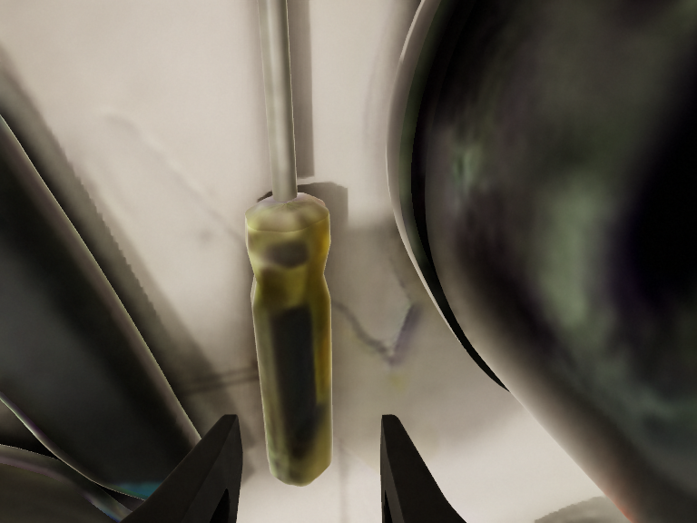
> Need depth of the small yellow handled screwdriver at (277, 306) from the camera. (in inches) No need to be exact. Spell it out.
Five inches
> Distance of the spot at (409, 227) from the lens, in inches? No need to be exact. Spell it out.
Five inches
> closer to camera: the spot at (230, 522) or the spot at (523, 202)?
The spot at (523, 202)
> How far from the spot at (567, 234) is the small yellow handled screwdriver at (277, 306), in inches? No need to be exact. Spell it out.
Three inches
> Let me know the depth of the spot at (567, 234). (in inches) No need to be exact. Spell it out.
Three inches
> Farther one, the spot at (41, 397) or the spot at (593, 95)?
The spot at (41, 397)
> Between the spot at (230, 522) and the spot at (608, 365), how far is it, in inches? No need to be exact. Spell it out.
Three inches
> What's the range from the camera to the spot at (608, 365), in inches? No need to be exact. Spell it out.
Three inches
